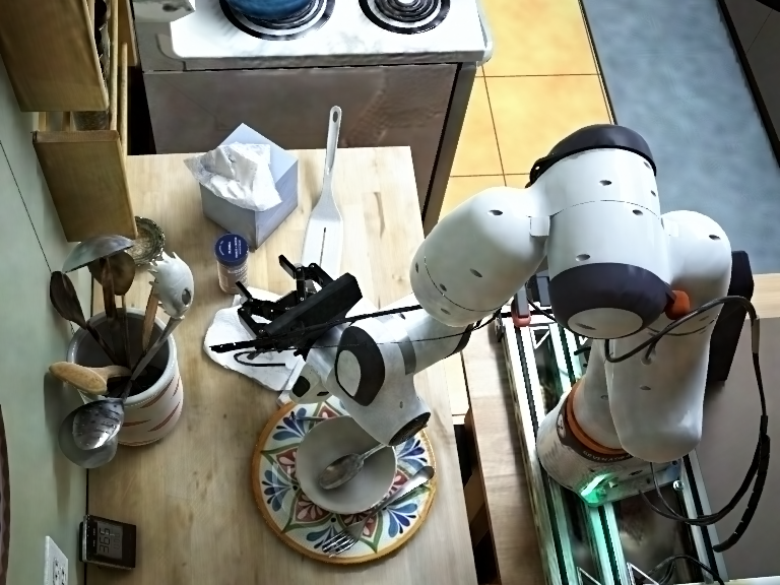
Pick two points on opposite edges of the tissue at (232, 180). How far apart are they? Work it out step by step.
Actual size: about 9.4 cm
Endpoints: (224, 145), (238, 205)
Size in pixels = sqrt((238 - 224)^2 + (205 - 145)^2) = 62 px
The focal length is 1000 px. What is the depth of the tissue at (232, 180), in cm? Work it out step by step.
Depth = focal length * actual size / size in pixels = 1000 * 9.4 / 62 = 151.6 cm
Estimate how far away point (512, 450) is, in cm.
157.5
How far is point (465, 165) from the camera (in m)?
2.887
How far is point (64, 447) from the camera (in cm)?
121.0
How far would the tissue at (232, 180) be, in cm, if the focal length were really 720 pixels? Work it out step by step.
Depth = focal length * actual size / size in pixels = 720 * 9.4 / 62 = 109.2 cm
